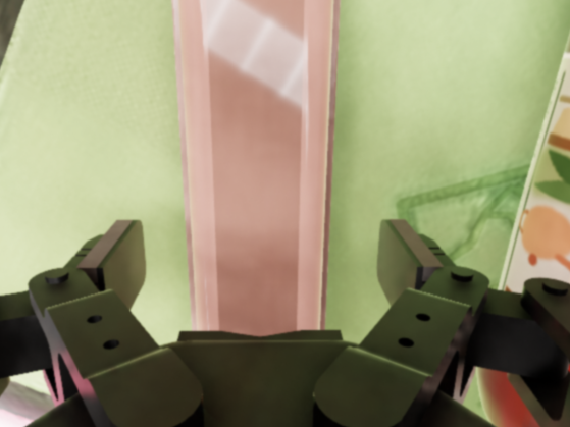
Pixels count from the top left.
Compute the norm of the vector from pixel [279, 197] to pixel [364, 13]. Answer in meters. A rough figure will do. Leave out the unit. 0.07
Estimate the distance that separates pixel [126, 110] and pixel [341, 62]. Answer in meters. A rough figure will do. Leave out the unit. 0.07
I need to know if pixel [364, 13] is closer than 0.06 metres to the camera. Yes or no? No
Has pixel [64, 95] got more than 0.4 metres of space between it and the camera? Yes or no? No
